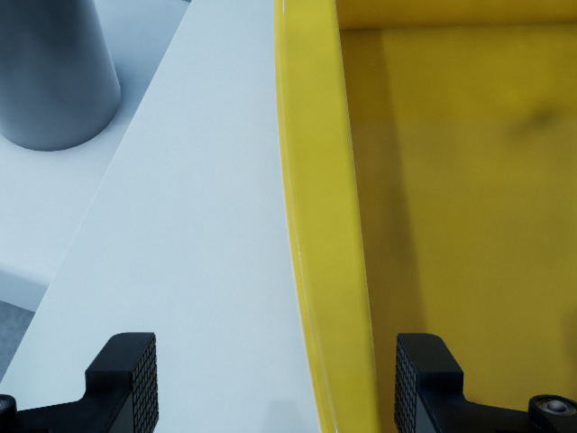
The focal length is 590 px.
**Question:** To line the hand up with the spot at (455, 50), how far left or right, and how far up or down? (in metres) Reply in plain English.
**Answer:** For the TCP to aim directly at the spot at (455, 50), the required in-plane correction is 0.067 m to the right and 0.075 m up.

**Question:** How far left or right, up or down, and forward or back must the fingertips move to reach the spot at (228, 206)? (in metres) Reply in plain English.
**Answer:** In the end effector's own frame, reaching the spot at (228, 206) takes a move of 0.018 m to the left, 0.019 m up and 0.098 m forward.

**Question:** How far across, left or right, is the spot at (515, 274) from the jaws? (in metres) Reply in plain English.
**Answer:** In the left-right direction, the spot at (515, 274) is displaced from the claw by 0.075 m to the right.

